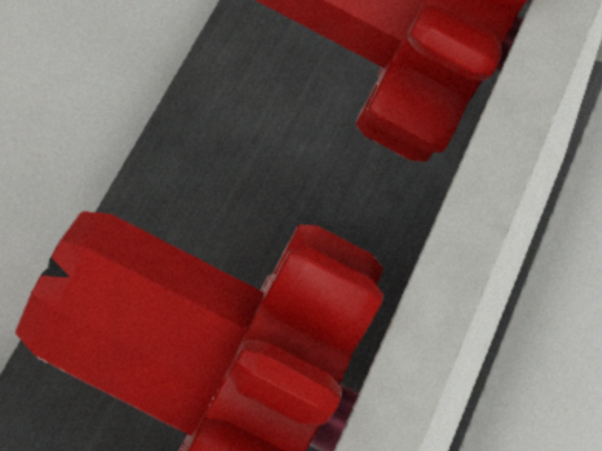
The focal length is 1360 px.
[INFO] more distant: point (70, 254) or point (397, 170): point (397, 170)
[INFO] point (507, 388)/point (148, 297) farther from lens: point (507, 388)
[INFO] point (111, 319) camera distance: 18.1 cm
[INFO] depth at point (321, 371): 17.3 cm
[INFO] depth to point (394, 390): 17.7 cm
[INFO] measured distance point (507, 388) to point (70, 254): 13.1 cm
